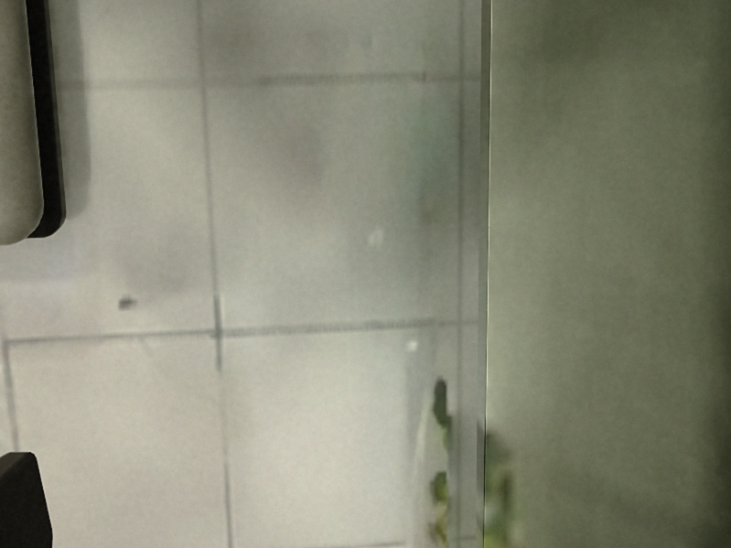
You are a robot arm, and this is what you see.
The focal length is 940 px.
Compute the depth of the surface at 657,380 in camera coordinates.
38.2 inches.

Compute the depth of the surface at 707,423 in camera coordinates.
39.0 inches.

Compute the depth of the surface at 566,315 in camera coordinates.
37.1 inches.

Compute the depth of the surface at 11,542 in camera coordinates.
3.8 inches.

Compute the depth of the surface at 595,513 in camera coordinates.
39.3 inches.

